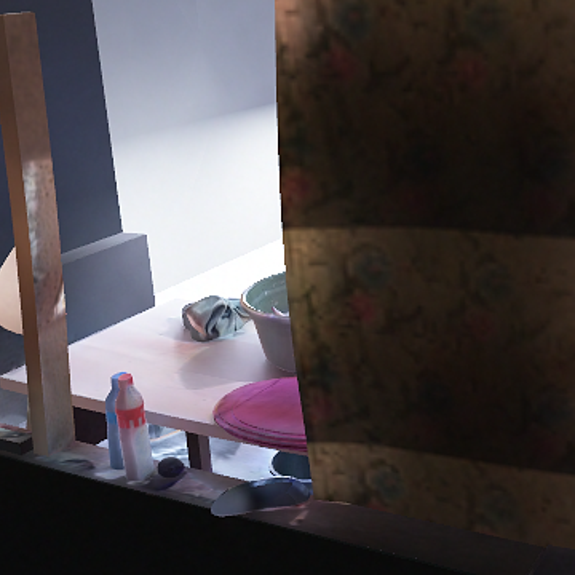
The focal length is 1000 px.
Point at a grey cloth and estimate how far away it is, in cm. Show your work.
Pixel: (219, 318)
Endpoints: (207, 296), (221, 335)
Size in pixels = sqrt((221 - 207)**2 + (335 - 296)**2) = 41 px
True size ~ 12.0 cm
Depth = focal length * true size / size in pixels = 1000 * 12.0 / 41 = 292.7 cm
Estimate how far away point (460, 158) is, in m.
1.721
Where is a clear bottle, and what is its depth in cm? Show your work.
Pixel: (138, 460)
Endpoints: (127, 391), (141, 480)
Size in pixels = sqrt((141 - 127)**2 + (480 - 391)**2) = 90 px
True size ~ 20.3 cm
Depth = focal length * true size / size in pixels = 1000 * 20.3 / 90 = 225.6 cm
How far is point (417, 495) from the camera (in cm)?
197.6
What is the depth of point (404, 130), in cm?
174.1
